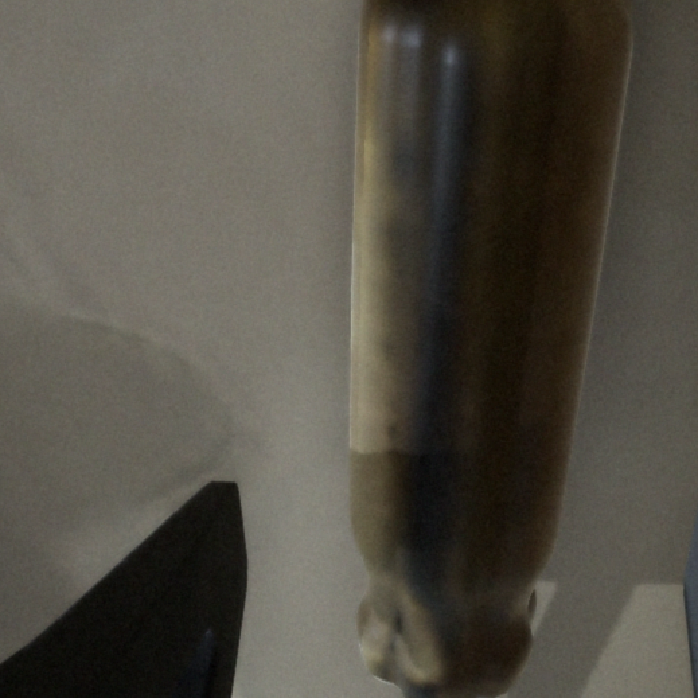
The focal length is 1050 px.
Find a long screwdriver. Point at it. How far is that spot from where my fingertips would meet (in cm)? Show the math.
Where the fingertips would meet: pixel (467, 532), depth ≈ 11.1 cm
Long screwdriver: pixel (457, 215), depth ≈ 8.1 cm
Forward = object depth − fingertip depth = 8.1 − 11.1 = -3.0 cm
Right of the fingertips ≈ -0.1 cm
Down from the fingertips ≈ -3.1 cm
Distance = √(forward² + right² + down²) = √((-3.0)² + (-0.1)² + (-3.1)²) = 4.3 cm
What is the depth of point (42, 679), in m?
0.07
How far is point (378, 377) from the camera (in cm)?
9.5
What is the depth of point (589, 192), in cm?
8.3
